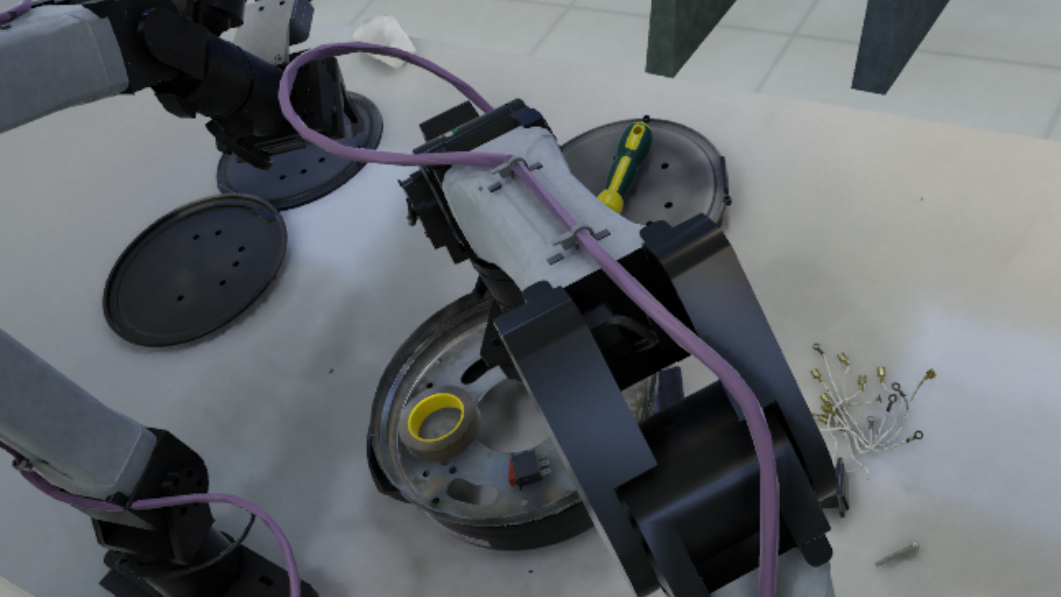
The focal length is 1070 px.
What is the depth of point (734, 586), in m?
0.411
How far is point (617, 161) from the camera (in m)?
1.008
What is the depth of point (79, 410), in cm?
69.0
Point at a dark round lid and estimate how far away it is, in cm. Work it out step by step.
Location: (168, 263)
Edges: (107, 322), (282, 217)
Apparent span = √((282 - 107)² + (322 - 217)²) = 204 px
Actual span ≈ 21.3 cm
Distance = focal length × actual span / apparent span = 1070 × 21.3 / 204 = 111.7 cm
